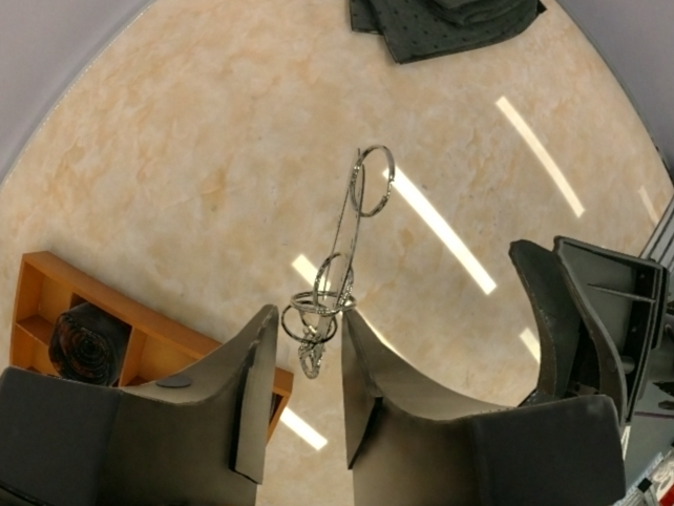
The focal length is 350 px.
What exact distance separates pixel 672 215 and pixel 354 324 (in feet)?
2.047

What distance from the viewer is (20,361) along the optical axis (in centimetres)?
31.3

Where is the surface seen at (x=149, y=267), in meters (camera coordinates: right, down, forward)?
(-0.206, 0.014, 0.348)

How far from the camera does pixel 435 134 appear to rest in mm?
358

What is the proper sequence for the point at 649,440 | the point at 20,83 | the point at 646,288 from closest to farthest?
1. the point at 646,288
2. the point at 20,83
3. the point at 649,440

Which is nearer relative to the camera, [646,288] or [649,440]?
[646,288]

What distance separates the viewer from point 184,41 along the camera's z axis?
329mm

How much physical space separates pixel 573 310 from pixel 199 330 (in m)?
0.354

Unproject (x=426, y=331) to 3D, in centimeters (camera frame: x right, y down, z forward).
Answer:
(10.0, 8.6, 37.5)

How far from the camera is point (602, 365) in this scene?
0.514ft

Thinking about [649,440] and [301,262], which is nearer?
[301,262]

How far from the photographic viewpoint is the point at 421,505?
3.8 centimetres

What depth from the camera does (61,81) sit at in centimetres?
33.7

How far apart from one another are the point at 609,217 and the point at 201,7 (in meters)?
0.591

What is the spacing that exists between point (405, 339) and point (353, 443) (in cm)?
29.1

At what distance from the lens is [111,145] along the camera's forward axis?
33.3 centimetres

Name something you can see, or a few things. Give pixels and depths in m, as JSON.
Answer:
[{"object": "grey metal plate", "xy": [356, 166], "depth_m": 0.116}]

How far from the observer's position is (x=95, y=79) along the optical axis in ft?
1.061
